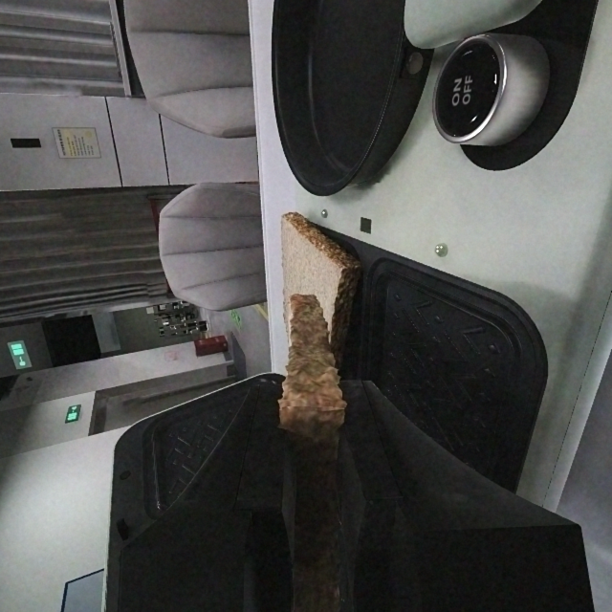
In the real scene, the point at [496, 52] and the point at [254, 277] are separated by 1.392 metres, point to point.
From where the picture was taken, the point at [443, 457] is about 0.076 metres away.
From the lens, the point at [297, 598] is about 0.109 metres away.
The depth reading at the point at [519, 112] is 0.118 metres.
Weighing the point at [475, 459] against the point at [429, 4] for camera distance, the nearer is the point at [429, 4].
